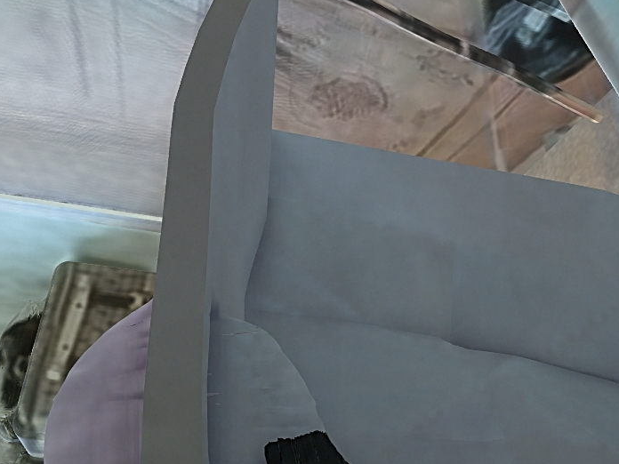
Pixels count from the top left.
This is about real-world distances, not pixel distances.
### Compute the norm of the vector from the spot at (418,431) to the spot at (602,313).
about 83mm

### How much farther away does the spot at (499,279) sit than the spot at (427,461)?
about 44mm

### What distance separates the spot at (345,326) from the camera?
about 142mm

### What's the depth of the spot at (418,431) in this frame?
about 123mm

